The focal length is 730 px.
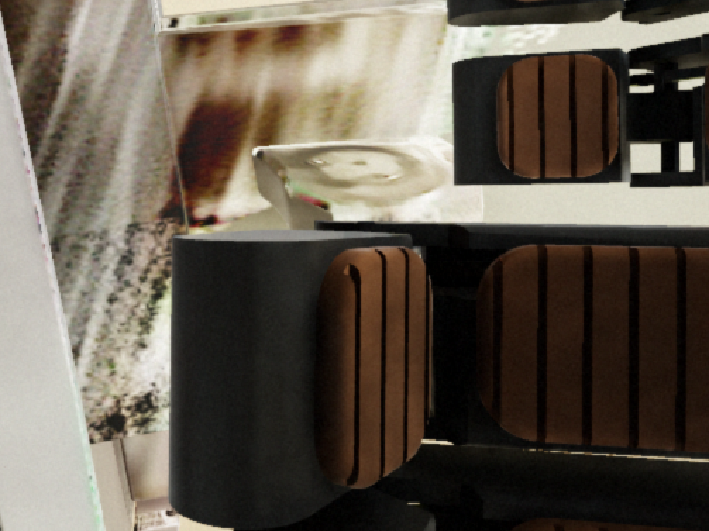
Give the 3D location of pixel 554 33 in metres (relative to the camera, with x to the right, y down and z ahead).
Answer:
(0.059, -0.070, 0.226)

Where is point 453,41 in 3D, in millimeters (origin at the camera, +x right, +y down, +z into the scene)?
(29, -68, 222)

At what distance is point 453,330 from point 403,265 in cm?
1.6

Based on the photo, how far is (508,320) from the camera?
6.9 centimetres

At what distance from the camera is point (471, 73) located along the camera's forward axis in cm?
11.3

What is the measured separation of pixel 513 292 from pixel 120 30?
16.3cm

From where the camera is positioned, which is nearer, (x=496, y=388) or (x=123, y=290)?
(x=496, y=388)

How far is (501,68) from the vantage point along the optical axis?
0.11 m

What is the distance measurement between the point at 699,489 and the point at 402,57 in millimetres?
164

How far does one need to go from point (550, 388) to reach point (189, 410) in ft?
0.11

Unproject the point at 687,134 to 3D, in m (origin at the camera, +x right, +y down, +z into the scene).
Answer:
(0.047, -0.019, 0.114)

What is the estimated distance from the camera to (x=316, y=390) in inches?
2.09

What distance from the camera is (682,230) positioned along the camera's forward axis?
0.237 feet

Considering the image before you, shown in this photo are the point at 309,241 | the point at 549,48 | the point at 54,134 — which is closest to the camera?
the point at 309,241

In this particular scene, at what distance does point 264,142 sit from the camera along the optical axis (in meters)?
0.21

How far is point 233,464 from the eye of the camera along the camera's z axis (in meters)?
0.05

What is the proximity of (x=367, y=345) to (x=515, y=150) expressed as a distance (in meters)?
0.06

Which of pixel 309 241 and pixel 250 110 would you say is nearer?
pixel 309 241

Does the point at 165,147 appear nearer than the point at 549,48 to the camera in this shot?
Yes

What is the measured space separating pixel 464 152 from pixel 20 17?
0.14 m

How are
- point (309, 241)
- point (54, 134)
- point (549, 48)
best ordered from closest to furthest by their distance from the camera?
1. point (309, 241)
2. point (54, 134)
3. point (549, 48)

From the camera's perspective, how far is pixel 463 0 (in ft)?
0.36

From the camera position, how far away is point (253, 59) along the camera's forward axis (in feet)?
0.68
